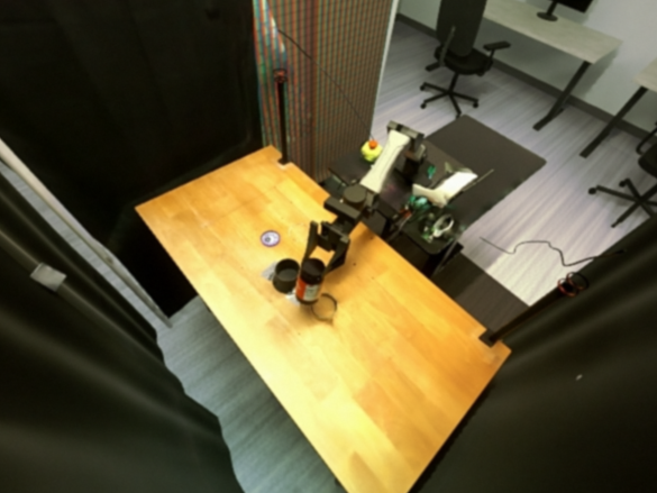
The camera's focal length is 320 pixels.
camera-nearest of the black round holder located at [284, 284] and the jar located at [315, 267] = jar
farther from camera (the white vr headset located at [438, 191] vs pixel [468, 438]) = white vr headset located at [438, 191]
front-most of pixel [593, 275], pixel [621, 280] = pixel [621, 280]
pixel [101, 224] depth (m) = 1.160
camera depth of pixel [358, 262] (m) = 1.102
